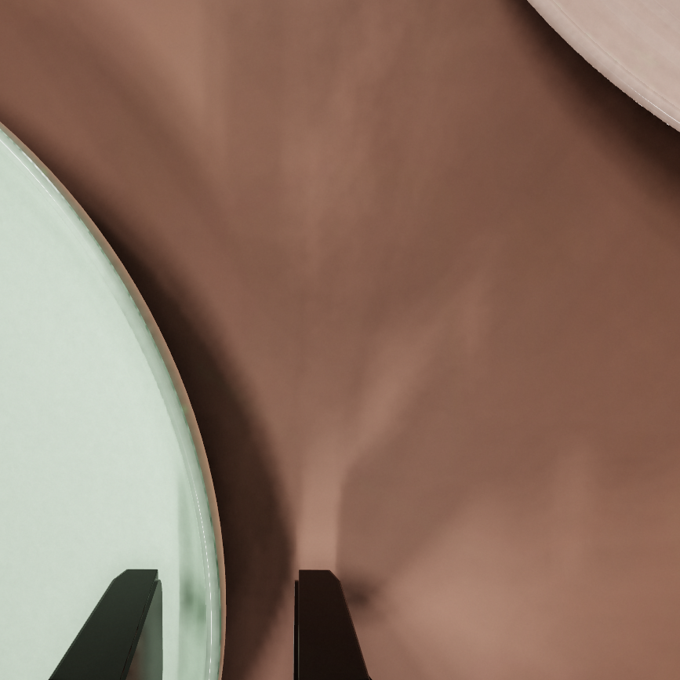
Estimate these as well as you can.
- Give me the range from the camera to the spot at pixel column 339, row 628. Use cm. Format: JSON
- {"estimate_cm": 14.1}
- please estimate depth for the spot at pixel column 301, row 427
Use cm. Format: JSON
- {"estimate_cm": 17.2}
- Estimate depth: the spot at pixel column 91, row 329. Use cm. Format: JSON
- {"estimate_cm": 17.2}
